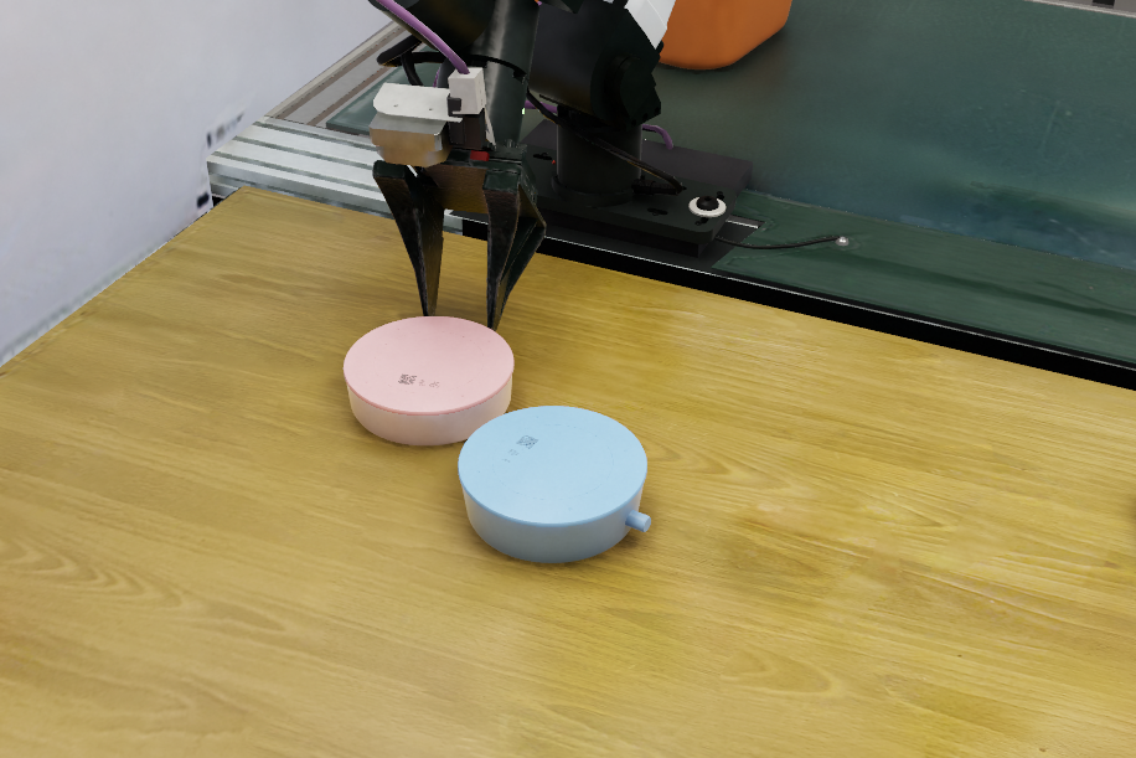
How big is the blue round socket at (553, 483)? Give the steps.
Physical size ~ 10.0 cm
Edge pixels: (462, 490), (645, 478)
Size in the image = sqrt((645 - 462)**2 + (490 - 478)**2) = 183 px
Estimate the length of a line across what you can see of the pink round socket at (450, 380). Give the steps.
Physical size ~ 10.0 cm
Edge pixels: (344, 380), (512, 380)
Size in the image = 512 - 344 = 168 px
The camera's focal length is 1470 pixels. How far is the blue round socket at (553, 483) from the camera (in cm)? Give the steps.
Distance from the camera = focal length * physical size / size in the image = 1470 * 10.0 / 183 = 80.3 cm
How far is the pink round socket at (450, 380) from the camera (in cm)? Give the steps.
Distance from the camera = focal length * physical size / size in the image = 1470 * 10.0 / 168 = 87.5 cm
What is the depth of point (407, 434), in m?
0.873
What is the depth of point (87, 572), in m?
0.784
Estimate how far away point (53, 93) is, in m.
0.979
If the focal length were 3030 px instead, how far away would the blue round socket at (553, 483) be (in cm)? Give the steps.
Distance from the camera = focal length * physical size / size in the image = 3030 * 10.0 / 183 = 165.6 cm
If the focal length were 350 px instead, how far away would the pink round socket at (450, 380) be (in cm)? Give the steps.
Distance from the camera = focal length * physical size / size in the image = 350 * 10.0 / 168 = 20.8 cm
